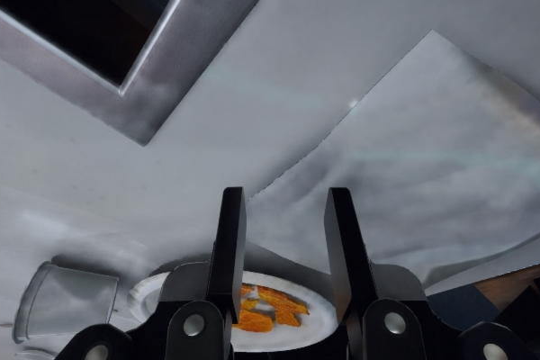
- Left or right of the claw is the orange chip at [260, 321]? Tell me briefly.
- The orange chip at [260, 321] is positioned to the gripper's left.
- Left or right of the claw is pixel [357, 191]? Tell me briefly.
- Pixel [357, 191] is positioned to the gripper's right.
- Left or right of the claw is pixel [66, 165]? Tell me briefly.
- Pixel [66, 165] is positioned to the gripper's left.
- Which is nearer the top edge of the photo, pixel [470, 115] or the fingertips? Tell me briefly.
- Pixel [470, 115] is closer to the top edge than the fingertips.
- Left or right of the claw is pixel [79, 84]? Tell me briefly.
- Pixel [79, 84] is positioned to the gripper's left.
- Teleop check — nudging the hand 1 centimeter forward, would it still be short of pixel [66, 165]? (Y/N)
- Y
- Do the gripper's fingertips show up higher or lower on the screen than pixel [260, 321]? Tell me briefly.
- The gripper's fingertips are higher in the photo.
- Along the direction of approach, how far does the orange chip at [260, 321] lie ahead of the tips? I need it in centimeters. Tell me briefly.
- The approach depth from the fingertips to the orange chip at [260, 321] is about 1.8 centimeters.
